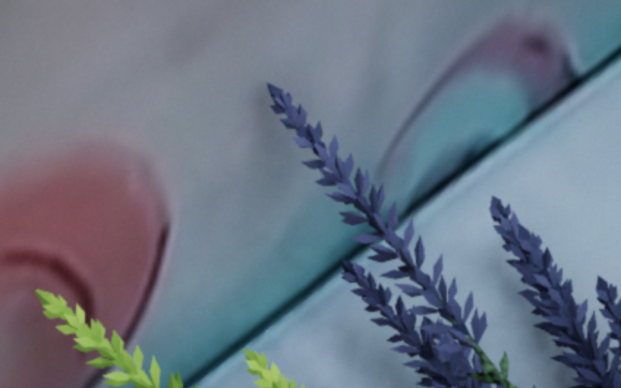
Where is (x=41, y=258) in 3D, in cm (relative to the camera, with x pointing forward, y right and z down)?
(50.8, -6.4, 1.5)

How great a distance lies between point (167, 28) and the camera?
489 millimetres

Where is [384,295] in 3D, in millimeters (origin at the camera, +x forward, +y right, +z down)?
(555, 19, 26)

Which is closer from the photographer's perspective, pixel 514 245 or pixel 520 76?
pixel 514 245

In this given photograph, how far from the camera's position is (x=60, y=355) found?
53.8 centimetres

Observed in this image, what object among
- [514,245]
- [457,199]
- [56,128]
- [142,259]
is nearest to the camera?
[56,128]

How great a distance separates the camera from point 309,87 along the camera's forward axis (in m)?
0.544

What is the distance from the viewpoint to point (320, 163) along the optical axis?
0.515 metres

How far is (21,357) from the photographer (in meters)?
0.527

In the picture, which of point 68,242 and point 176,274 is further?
point 176,274

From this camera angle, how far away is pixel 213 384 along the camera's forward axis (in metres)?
0.587

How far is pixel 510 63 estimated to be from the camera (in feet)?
2.010

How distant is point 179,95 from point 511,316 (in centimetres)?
13.0

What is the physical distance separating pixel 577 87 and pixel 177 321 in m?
0.156

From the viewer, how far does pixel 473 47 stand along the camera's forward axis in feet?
1.944

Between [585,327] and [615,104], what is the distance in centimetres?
8.5

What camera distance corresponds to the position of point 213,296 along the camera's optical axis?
571mm

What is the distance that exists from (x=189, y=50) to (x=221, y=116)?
29 millimetres

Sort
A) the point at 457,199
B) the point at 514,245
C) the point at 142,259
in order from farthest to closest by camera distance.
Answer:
1. the point at 457,199
2. the point at 514,245
3. the point at 142,259

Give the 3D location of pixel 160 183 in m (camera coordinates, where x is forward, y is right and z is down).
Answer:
(0.524, -0.037, -0.003)

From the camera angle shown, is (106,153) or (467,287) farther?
(467,287)

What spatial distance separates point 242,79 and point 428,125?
3.75 inches

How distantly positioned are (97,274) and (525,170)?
0.151m
